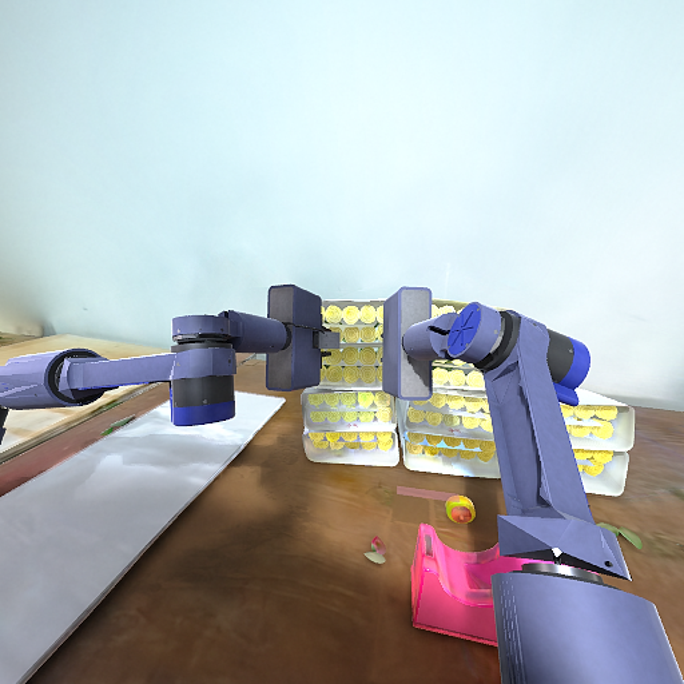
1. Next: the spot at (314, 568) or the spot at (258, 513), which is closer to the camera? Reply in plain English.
Of the spot at (258, 513) and the spot at (314, 568), the one nearer the lens is the spot at (314, 568).
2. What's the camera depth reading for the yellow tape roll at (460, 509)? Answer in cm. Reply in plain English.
The photo places the yellow tape roll at (460, 509) at a depth of 46.5 cm.
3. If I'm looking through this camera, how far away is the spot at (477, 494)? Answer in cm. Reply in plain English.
The depth at the spot at (477, 494) is 54.0 cm.
